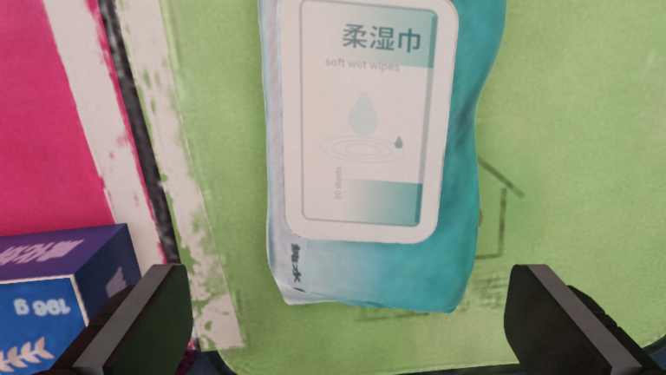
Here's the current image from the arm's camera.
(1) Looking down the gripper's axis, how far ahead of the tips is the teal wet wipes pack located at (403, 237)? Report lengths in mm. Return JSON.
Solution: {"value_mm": 70}
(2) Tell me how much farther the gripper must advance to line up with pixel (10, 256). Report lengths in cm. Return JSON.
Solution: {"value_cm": 8.2}
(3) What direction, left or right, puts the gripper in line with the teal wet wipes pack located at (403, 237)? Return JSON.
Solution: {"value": "right"}
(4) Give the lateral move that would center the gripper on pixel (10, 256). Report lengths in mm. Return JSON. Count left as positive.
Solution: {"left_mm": 156}
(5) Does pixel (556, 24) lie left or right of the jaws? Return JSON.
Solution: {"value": "right"}
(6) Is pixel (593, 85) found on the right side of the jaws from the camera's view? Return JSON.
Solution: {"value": true}
